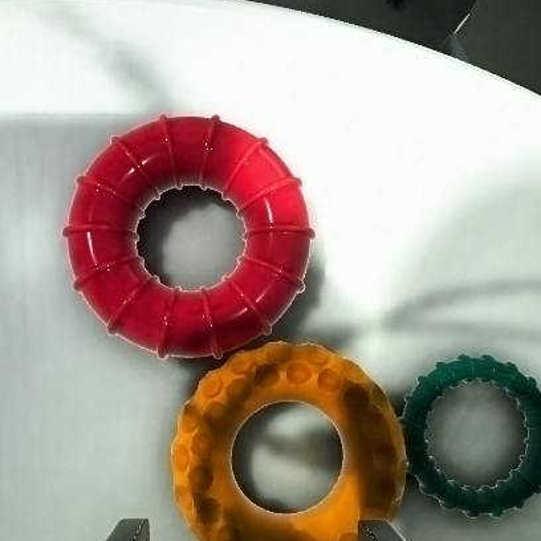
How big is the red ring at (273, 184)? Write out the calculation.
Physical size ≈ 9.3 cm
Edges: (62, 236), (315, 236)
Size in pixels = 315 - 62 = 253 px
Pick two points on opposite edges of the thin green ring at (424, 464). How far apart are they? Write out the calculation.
Physical size ≈ 6.2 cm
Edges: (468, 356), (493, 517)
Size in pixels = sqrt((493 - 468)^2 + (517 - 356)^2) = 163 px
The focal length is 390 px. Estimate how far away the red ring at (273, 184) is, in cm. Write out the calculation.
Distance = focal length * physical size / size in pixels = 390 * 9.3 / 253 = 14.3 cm
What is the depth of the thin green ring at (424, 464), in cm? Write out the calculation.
Distance = focal length * physical size / size in pixels = 390 * 6.2 / 163 = 14.8 cm
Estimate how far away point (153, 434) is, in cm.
16.1
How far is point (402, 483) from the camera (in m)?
0.144
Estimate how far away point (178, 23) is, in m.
0.174
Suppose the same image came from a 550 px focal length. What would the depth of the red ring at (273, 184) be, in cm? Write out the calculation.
Distance = focal length * physical size / size in pixels = 550 * 9.3 / 253 = 20.2 cm
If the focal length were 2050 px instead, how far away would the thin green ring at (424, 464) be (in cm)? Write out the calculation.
Distance = focal length * physical size / size in pixels = 2050 * 6.2 / 163 = 78.0 cm
